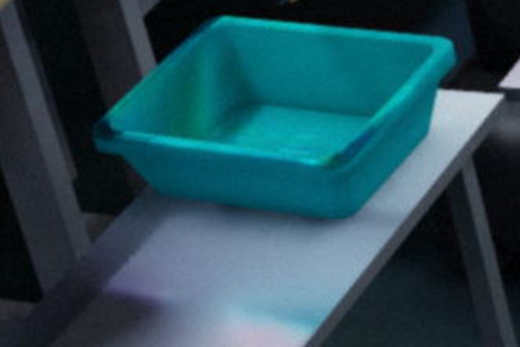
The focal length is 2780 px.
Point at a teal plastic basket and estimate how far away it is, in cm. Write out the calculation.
Pixel: (208, 138)
Edge pixels: (120, 102), (428, 132)
Size in pixels = √((428 - 120)² + (132 - 102)²) = 309 px
Actual size ≈ 36.8 cm
Depth = focal length × actual size / size in pixels = 2780 × 36.8 / 309 = 331.1 cm
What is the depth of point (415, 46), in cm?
326.0
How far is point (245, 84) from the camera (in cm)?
342.3
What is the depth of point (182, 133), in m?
3.35
